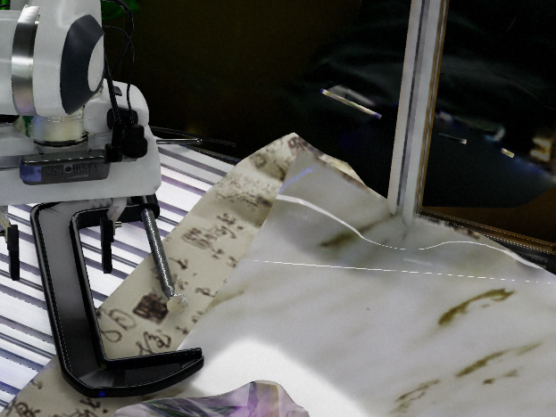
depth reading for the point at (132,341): 225cm
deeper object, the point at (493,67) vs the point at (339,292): the point at (493,67)
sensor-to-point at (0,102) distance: 207cm
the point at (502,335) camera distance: 231cm
